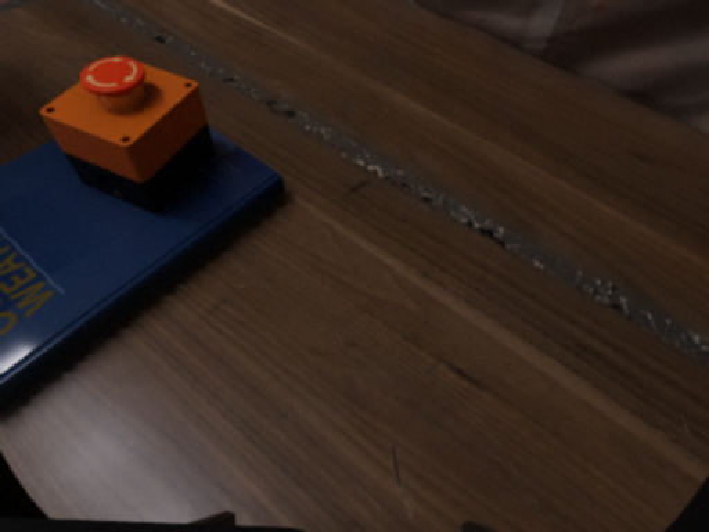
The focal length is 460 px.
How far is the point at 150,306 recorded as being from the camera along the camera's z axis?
0.32m

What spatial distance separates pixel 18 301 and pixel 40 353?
43 mm

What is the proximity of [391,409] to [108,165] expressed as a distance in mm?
244

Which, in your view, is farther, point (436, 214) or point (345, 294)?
point (436, 214)

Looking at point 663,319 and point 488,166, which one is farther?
point 488,166

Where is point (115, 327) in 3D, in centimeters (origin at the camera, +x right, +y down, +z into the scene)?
(-16.1, 4.1, 30.7)

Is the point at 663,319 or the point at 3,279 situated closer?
the point at 3,279

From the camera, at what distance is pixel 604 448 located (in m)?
0.28

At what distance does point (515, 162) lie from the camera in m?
0.42

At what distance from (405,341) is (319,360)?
0.196ft

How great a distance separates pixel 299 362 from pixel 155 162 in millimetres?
165

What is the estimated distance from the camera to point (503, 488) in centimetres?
26.1

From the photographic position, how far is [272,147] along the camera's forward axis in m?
0.42

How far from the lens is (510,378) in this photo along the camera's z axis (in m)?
0.30

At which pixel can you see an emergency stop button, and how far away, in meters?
[123,135], 0.285 meters

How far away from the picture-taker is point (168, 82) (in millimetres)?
318

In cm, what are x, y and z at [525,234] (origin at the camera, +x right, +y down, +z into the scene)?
(13.8, -2.5, 37.0)

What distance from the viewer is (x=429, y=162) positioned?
0.41 metres
